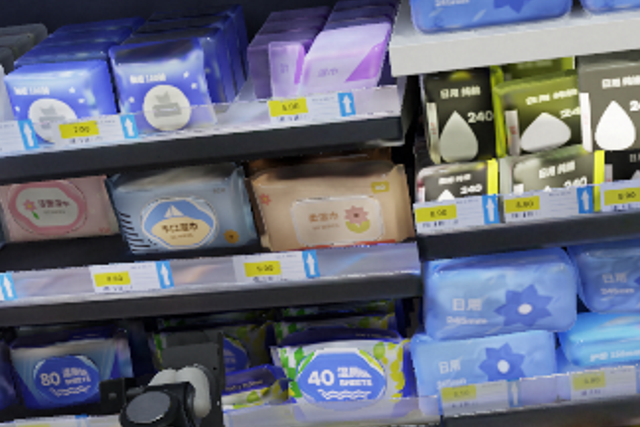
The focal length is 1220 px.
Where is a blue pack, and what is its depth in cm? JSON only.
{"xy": [455, 368], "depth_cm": 152.8}
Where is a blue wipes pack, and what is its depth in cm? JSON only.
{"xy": [97, 358], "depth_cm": 164.2}
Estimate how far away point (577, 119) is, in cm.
137.7
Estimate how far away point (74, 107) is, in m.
1.390
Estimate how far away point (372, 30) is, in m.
1.385
